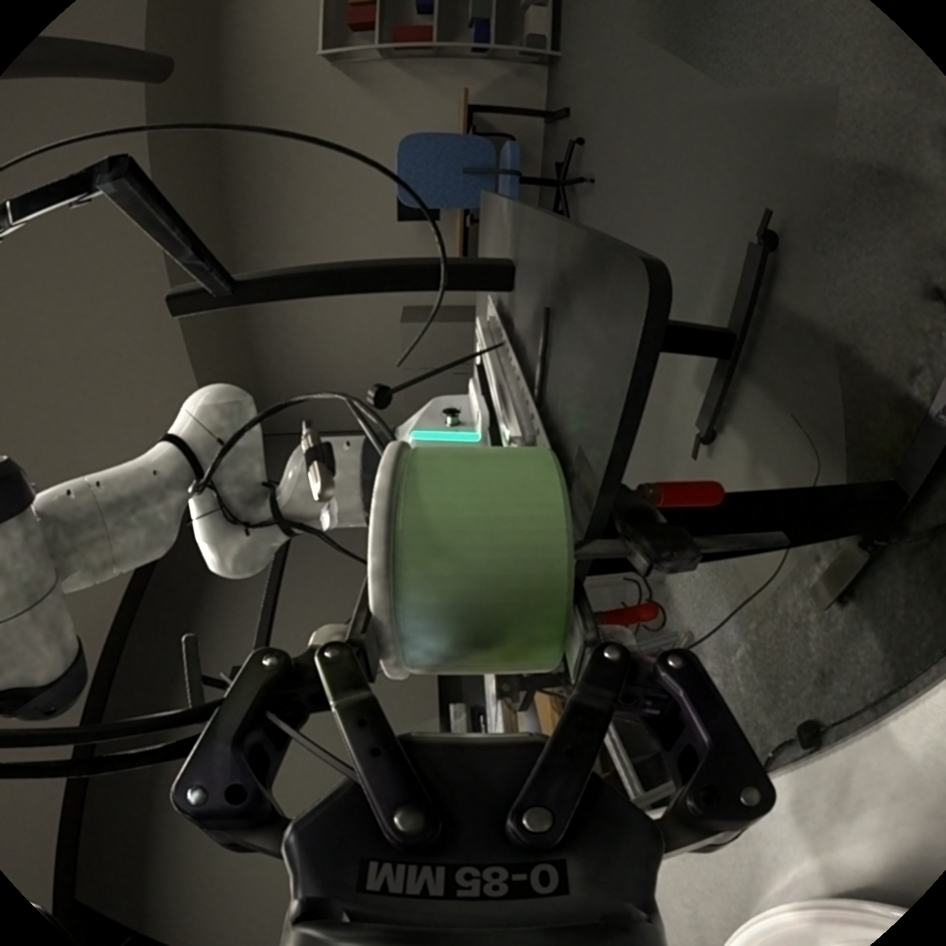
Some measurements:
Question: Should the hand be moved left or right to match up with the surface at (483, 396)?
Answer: right

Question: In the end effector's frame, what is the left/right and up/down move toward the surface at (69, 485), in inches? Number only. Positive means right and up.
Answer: [-15.4, -0.7]

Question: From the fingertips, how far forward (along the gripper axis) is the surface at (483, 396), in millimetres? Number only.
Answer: 364

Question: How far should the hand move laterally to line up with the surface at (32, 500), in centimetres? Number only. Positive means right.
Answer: -33.1

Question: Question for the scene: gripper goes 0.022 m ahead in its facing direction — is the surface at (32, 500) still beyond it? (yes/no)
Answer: yes

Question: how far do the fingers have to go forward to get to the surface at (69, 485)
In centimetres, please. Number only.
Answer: 12.1

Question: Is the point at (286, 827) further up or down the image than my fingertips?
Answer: down

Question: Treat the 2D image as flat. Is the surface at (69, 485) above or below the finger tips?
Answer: above

